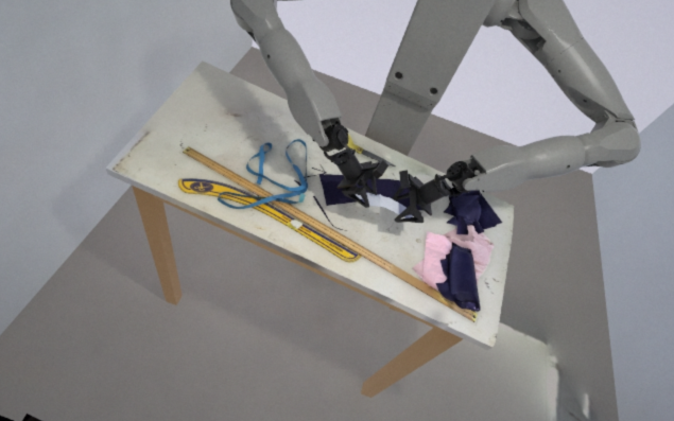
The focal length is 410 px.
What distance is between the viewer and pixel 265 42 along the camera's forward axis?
108.7cm

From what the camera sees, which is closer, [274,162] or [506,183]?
[506,183]

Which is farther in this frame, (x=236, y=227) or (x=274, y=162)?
(x=274, y=162)

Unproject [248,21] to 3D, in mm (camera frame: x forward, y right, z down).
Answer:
(1096, -233, -500)

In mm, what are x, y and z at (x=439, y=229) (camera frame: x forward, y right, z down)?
(1353, 337, 62)

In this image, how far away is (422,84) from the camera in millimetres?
1291

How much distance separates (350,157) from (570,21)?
686mm

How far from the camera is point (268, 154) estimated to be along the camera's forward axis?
1.366m

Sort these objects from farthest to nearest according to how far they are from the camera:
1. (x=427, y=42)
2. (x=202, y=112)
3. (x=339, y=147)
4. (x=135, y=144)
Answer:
(x=202, y=112) > (x=135, y=144) > (x=427, y=42) > (x=339, y=147)

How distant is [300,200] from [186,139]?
42.2 cm

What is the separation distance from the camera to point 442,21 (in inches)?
44.50

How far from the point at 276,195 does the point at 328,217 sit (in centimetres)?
17.3

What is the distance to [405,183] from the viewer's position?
3.609ft

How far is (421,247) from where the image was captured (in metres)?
1.297

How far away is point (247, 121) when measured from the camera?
4.682 feet

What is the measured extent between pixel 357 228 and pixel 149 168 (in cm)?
65.1

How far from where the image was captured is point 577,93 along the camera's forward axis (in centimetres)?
113.7

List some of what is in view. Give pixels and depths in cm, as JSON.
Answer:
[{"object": "blue tape measure", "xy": [301, 190], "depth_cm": 131.0}, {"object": "yellow curved ruler", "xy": [341, 250], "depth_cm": 122.0}, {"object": "light pink sheet", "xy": [433, 259], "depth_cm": 127.6}, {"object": "long wooden ruler", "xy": [409, 278], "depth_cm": 121.7}]
